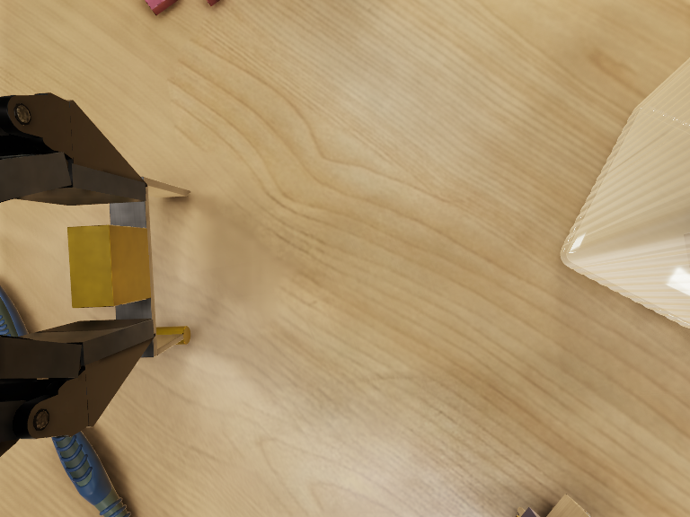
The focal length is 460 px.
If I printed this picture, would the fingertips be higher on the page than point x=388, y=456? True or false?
true
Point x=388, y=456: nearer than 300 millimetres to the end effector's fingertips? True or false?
true
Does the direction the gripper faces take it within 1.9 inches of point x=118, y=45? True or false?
false
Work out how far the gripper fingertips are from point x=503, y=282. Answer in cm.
15.2 centimetres
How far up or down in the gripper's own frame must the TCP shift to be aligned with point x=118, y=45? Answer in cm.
up: 10.3 centimetres
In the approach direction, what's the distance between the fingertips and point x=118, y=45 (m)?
0.071 metres
